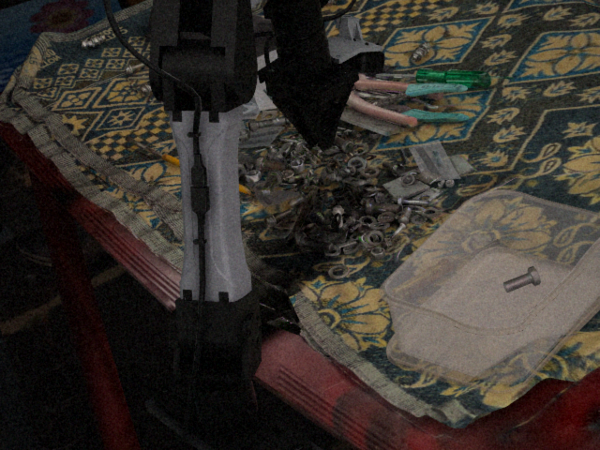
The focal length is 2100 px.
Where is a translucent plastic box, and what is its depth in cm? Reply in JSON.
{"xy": [450, 310], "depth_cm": 227.7}
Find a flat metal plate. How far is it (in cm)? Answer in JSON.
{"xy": [355, 115], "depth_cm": 263.4}
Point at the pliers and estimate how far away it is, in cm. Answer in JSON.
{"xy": [399, 119], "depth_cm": 260.0}
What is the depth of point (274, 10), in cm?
226.6
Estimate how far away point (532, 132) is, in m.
2.552
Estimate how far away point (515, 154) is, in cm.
252.0
